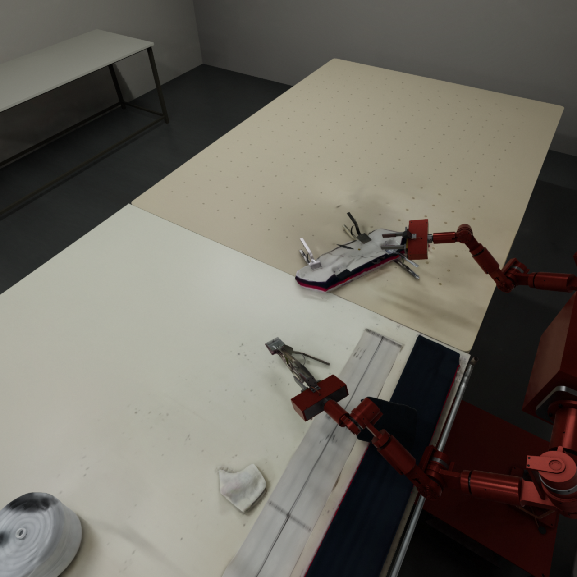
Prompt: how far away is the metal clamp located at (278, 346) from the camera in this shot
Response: 1.45 m

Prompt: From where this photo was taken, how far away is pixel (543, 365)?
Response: 1.15 m

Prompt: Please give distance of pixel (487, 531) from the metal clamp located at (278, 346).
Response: 1.14 m

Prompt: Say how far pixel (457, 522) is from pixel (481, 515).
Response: 0.10 m

